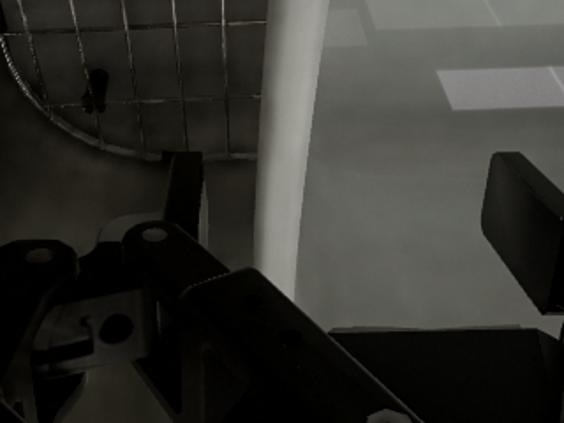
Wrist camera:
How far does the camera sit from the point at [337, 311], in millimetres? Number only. 361
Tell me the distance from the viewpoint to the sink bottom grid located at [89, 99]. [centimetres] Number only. 40.9
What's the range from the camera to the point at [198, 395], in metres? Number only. 0.103
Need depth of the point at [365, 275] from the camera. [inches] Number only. 15.0
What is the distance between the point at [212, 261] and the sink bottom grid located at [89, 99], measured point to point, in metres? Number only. 0.326
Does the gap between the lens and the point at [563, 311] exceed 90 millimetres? yes
